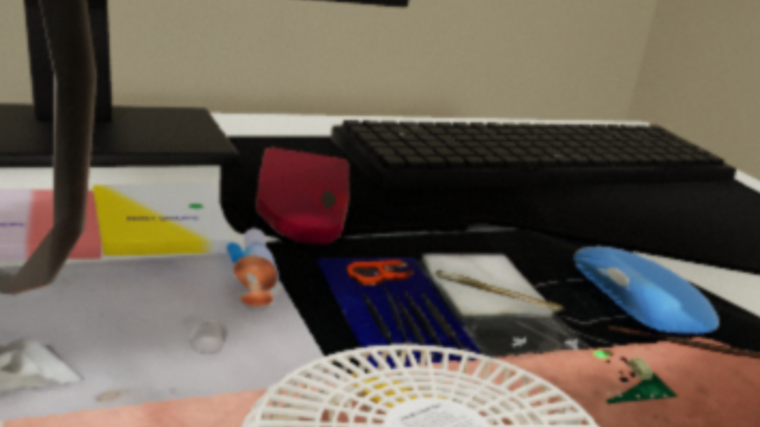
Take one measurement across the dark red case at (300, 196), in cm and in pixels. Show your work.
True span ≈ 6.7 cm
Edge pixels: (258, 190), (347, 204)
Span in the image = sqrt((347 - 258)^2 + (204 - 190)^2) = 90 px
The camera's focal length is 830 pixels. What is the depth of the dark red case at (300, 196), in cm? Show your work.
Distance from the camera = focal length * true span / span in the image = 830 * 6.7 / 90 = 61.8 cm
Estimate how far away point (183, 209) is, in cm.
58.4
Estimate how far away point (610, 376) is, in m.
0.492
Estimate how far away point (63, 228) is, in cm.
12.4
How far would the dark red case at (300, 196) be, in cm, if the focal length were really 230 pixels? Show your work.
Distance from the camera = focal length * true span / span in the image = 230 * 6.7 / 90 = 17.1 cm
